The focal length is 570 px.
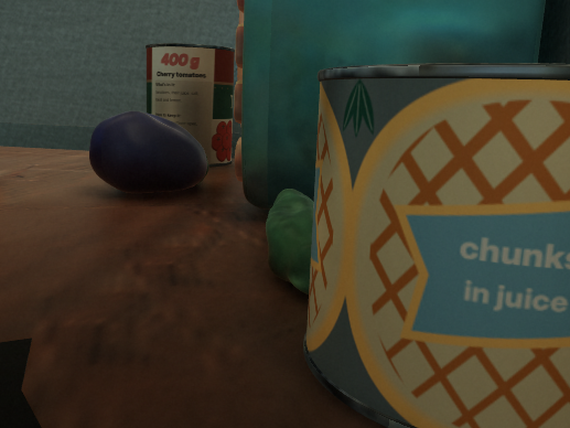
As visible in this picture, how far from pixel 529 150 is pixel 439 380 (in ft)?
0.110

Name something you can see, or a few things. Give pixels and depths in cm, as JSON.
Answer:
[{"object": "purple toy eggplant", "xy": [130, 140], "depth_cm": 25.7}]

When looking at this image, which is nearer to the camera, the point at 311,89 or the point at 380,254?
the point at 380,254

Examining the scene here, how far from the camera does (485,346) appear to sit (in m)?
0.078

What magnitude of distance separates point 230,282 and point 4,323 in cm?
5.6

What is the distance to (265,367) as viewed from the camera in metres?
0.104

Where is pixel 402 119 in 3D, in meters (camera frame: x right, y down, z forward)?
(0.016, -0.013, 0.079)

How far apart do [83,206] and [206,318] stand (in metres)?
0.137

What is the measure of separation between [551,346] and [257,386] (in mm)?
46

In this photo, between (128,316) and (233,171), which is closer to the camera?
(128,316)

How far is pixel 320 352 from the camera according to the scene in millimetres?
100

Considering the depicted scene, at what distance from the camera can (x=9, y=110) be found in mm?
523

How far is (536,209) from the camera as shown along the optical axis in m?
0.073

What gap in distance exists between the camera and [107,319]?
122mm

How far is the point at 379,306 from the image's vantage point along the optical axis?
0.280 ft

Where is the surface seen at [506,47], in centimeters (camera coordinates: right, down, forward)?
(7.7, -5.8, 20.2)

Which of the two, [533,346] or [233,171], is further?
[233,171]

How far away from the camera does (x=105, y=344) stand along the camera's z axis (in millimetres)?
109
